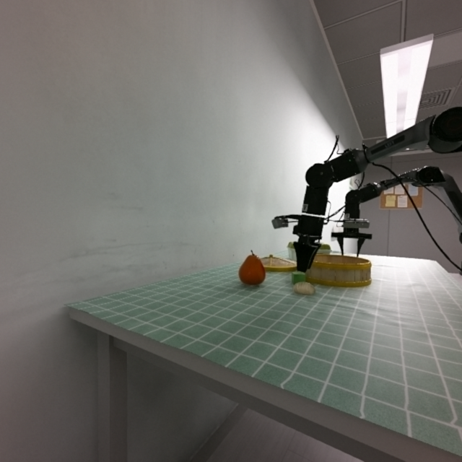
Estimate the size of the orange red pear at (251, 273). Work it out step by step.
Real size ≈ 7.9 cm
Endpoints: (245, 284), (260, 261)
Size in the image = √((260 − 245)² + (284 − 261)²) = 27 px
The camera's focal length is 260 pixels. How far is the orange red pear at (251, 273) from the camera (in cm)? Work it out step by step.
Depth = focal length × real size ÷ size in the image = 260 × 7.9 ÷ 27 = 76.1 cm
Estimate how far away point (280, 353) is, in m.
0.362
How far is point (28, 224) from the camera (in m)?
0.495
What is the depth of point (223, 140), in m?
1.040
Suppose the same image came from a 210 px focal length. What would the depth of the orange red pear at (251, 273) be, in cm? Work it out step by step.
Depth = focal length × real size ÷ size in the image = 210 × 7.9 ÷ 27 = 61.4 cm
